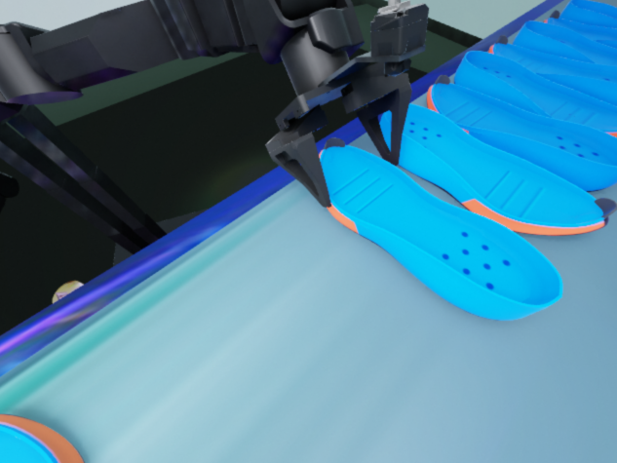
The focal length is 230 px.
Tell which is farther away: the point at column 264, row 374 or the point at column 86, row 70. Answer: the point at column 86, row 70
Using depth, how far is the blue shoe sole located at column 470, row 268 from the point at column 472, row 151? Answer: 0.159 m
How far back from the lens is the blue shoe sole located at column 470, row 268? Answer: 0.192 m
